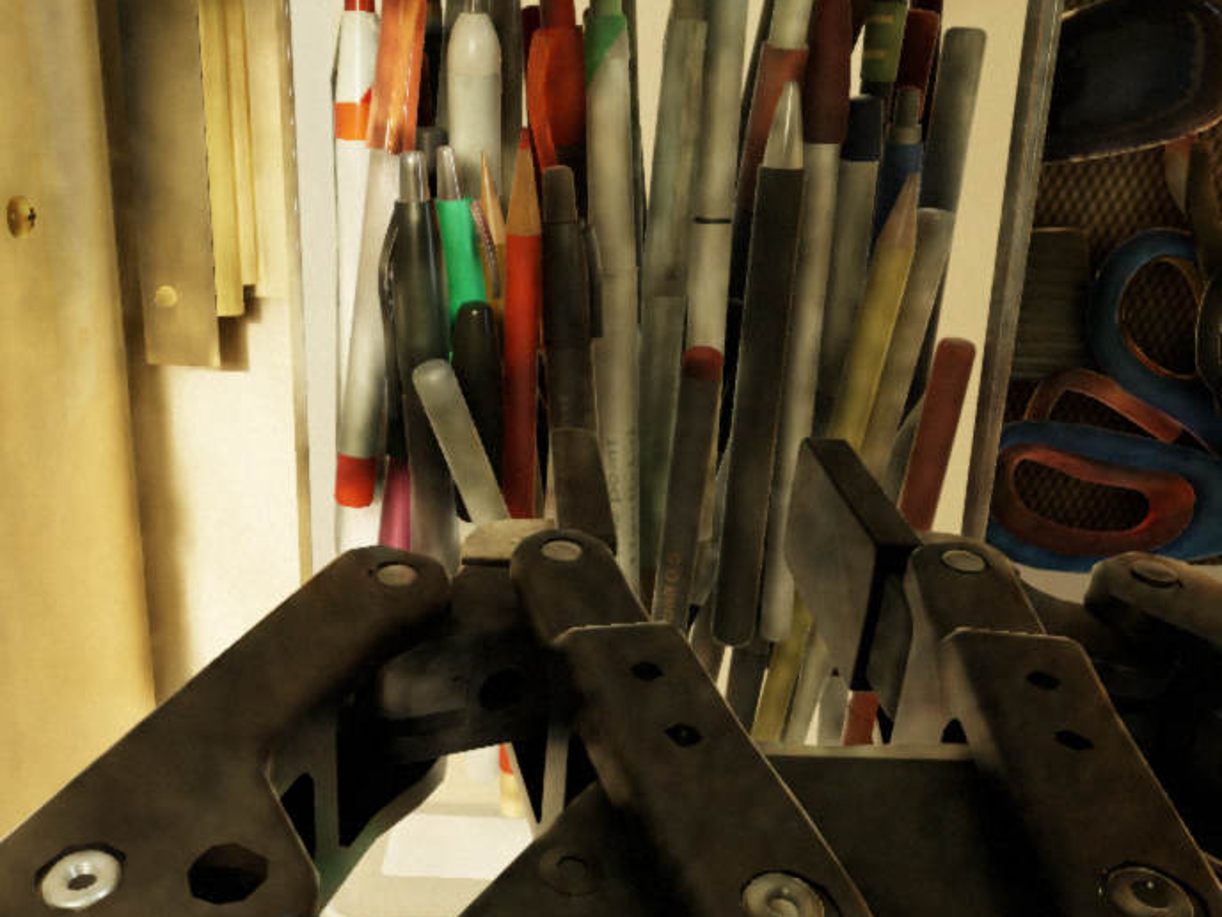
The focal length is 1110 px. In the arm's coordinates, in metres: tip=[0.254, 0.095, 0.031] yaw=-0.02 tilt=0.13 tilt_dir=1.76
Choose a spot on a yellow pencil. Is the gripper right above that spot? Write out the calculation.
Yellow pencil: pixel (878, 292)
Spot straight below the gripper: (633, 374)
Offset right in the picture: about 0.051 m
Offset up in the picture: about 0.023 m
Picture right, in the arm's axes = (cos(yaw), sin(yaw)) = (cos(-0.02), sin(-0.02)) = (1.000, -0.020)
Picture up, in the arm's axes = (-sin(yaw), cos(yaw)) = (0.020, 1.000)
Move = offset right * picture right + offset up * picture up = 0.051 * (1.000, -0.020) + 0.023 * (0.020, 1.000) = (0.051, 0.022) m
New position = tip + move = (0.254, 0.095) + (0.051, 0.022) = (0.305, 0.117) m
Distance to move = sqrt(0.051^2 + 0.022^2) = 0.056 m
Lined up (within 0.02 m)? 0.056 >= 0.02, so no
